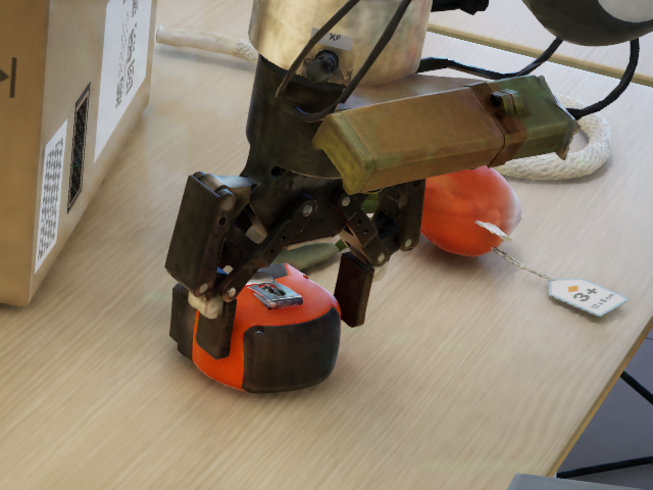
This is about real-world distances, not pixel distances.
1. Work out how far the point at 544,163 is from the point at 126,287.
Roughly 0.34 m.
2. How much distance lies between the point at 314,459 and the point at 68,471, point to point?
Roughly 0.13 m.
3. For this image, determine the depth of the point at 126,287.
Roughly 1.40 m.
4. Camera distance of the point at 504,34?
Roughly 1.87 m.
5. The point at 314,459 and the point at 544,163: which one is nearer to the camera?
The point at 314,459.
6. Report the point-to-point distance between the point at 399,431 and the point at 299,173.
Roughly 0.15 m.
7. In this photo, does the point at 399,431 lie less than 0.59 m from the point the shot was taken from?
No.
